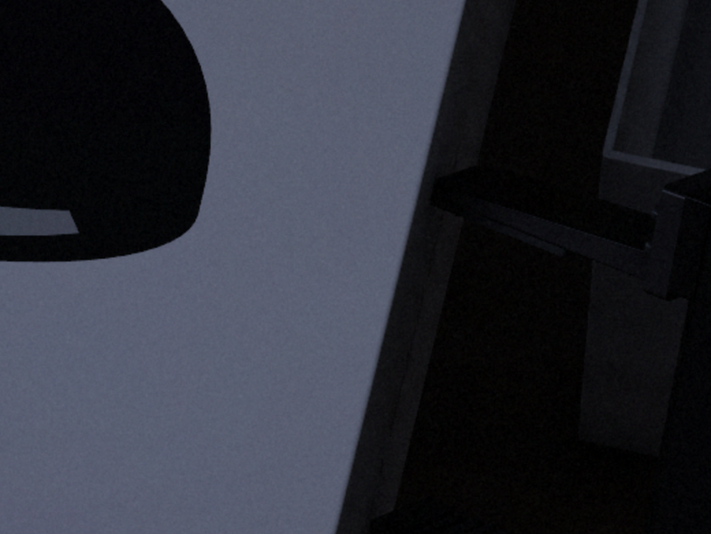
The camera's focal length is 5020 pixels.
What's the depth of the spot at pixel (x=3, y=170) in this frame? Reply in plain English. From where the picture was taken, the spot at pixel (x=3, y=170) is about 1108 millimetres away.
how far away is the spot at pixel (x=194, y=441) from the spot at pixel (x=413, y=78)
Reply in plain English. The spot at pixel (x=413, y=78) and the spot at pixel (x=194, y=441) sit about 98 millimetres from each other.
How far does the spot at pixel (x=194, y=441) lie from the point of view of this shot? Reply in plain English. Measured from the camera, the spot at pixel (x=194, y=441) is 1086 millimetres away.
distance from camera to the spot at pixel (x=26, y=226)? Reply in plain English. Relative to the camera, the spot at pixel (x=26, y=226) sits at a depth of 1103 millimetres.
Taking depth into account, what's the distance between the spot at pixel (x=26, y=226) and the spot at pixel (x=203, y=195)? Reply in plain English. The straight-line distance between the spot at pixel (x=26, y=226) and the spot at pixel (x=203, y=195) is 39 millimetres.
